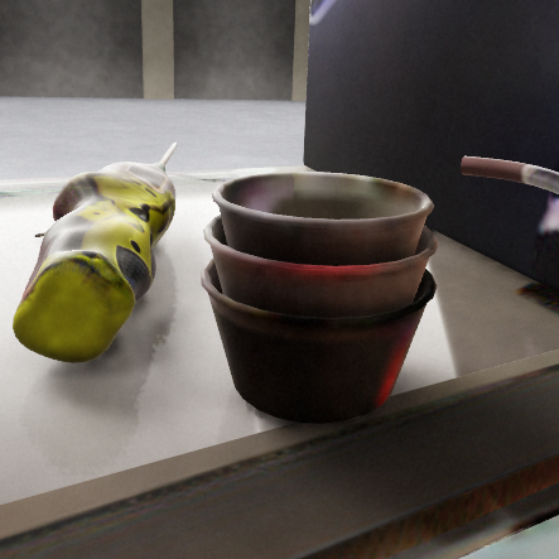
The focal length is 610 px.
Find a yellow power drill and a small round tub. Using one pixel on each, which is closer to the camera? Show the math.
Yellow power drill: at (116, 205), depth ≈ 31.6 cm
Small round tub: at (284, 388), depth ≈ 21.2 cm
Depths: 21.2 < 31.6
Closer to the camera: small round tub
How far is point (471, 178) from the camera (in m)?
0.419
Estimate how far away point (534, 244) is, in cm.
37.0
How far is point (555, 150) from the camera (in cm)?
35.0
